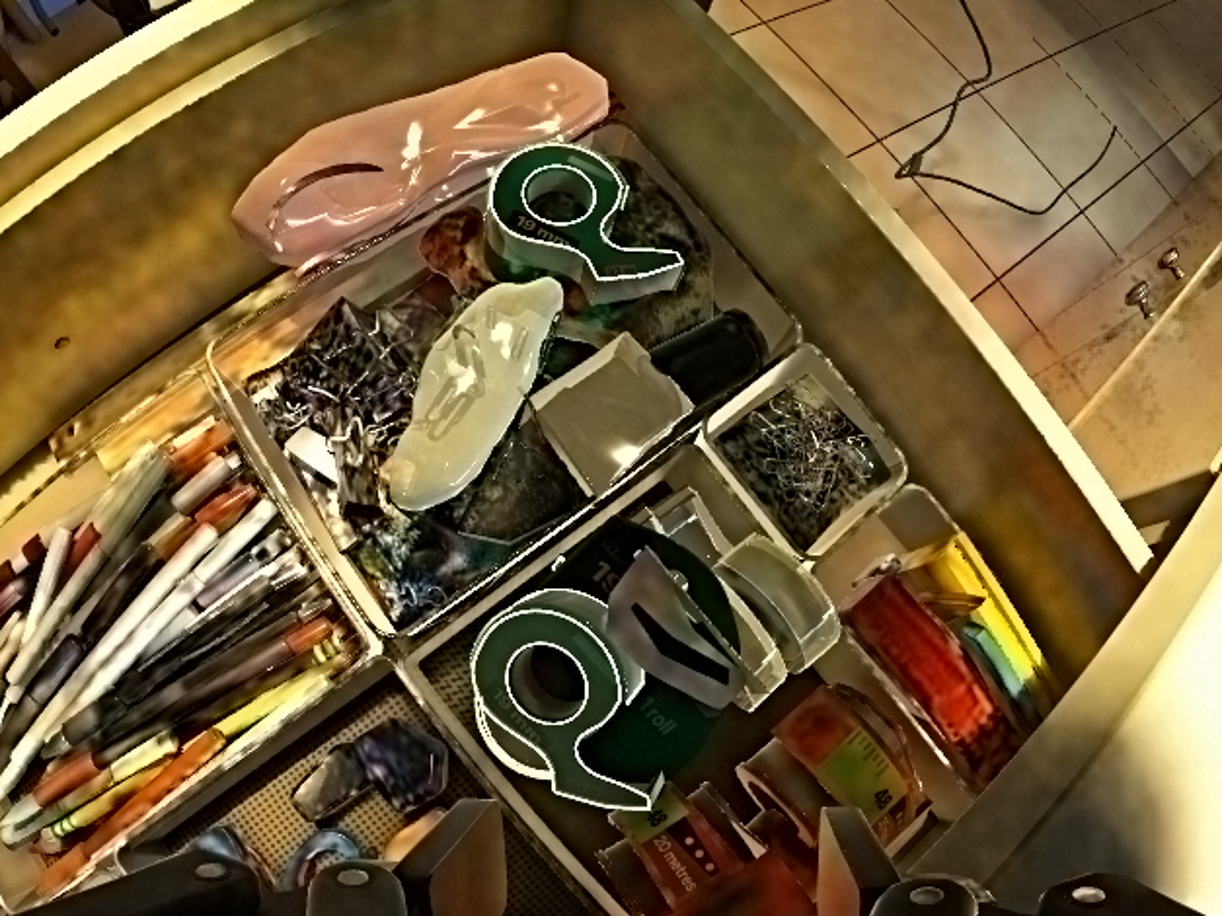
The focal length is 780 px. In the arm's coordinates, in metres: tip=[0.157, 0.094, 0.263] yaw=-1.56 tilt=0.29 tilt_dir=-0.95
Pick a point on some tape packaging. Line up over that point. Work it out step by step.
Tape packaging: pixel (852, 755)
Going straight down, the gripper lands at: (577, 749)
Gap right in the picture ≈ 0.103 m
Gap up in the picture ≈ -0.002 m
Picture right, in the arm's axes = (cos(yaw), sin(yaw)) = (cos(-1.56), sin(-1.56)) = (0.011, -1.000)
Picture up, in the arm's axes = (-sin(yaw), cos(yaw)) = (1.000, 0.011)
Move = gap right · picture right + gap up · picture up = 0.103 · (0.011, -1.000) + (-0.002) · (1.000, 0.011) = (-0.001, -0.103) m
Target = tip + move = (0.157, 0.094) + (-0.001, -0.103) = (0.156, -0.009) m
Distance to move = √((-0.001)² + (-0.103)²) = 0.103 m
Lined up already (within 0.02 m)? 0.103 ≥ 0.02, so no
